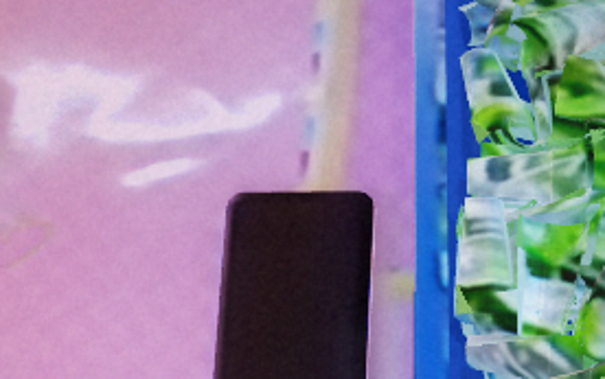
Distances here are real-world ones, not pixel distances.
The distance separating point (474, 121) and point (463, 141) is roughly 0.02 m.
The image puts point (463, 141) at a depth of 0.78 m.
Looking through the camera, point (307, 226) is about 0.82 m away.
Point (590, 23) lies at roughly 0.75 m from the camera.
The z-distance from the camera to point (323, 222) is 0.82 m.
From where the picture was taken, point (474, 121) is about 0.76 m away.
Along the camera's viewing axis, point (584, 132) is 0.75 m out.
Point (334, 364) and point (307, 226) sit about 0.08 m from each other.
